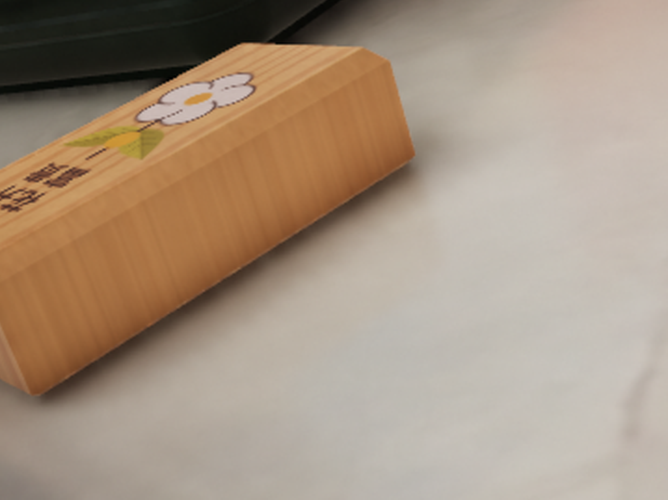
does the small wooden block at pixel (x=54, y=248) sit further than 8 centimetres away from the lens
yep
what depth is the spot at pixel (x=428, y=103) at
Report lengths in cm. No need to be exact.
~18 centimetres
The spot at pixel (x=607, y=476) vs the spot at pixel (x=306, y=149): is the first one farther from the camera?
nope
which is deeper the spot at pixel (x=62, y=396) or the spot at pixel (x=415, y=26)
the spot at pixel (x=415, y=26)
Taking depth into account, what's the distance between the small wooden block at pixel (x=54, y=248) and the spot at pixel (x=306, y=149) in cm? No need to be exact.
~3 centimetres
